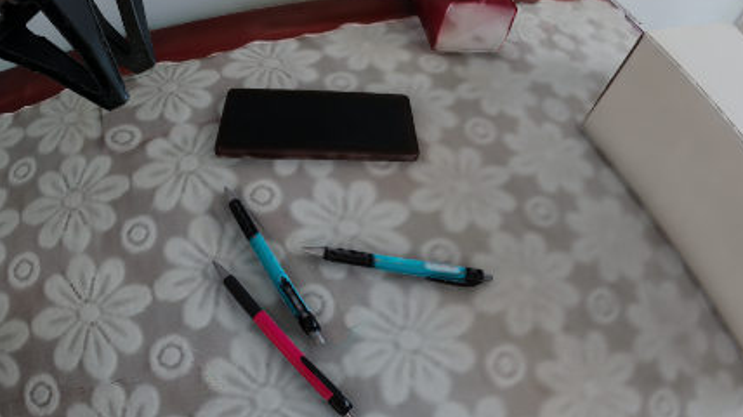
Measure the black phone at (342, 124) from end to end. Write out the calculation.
Real size ≈ 16.7 cm
Edges: (220, 123), (414, 126)
Size in the image = sqrt((414 - 220)^2 + (126 - 123)^2) = 194 px
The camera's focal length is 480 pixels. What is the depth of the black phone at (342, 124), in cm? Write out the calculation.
Distance from the camera = focal length * real size / size in the image = 480 * 16.7 / 194 = 41.3 cm
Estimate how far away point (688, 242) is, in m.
0.385
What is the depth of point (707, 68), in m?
0.366
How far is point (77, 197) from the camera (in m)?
0.318
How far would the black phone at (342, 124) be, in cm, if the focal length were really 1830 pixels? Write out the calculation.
Distance from the camera = focal length * real size / size in the image = 1830 * 16.7 / 194 = 157.5 cm
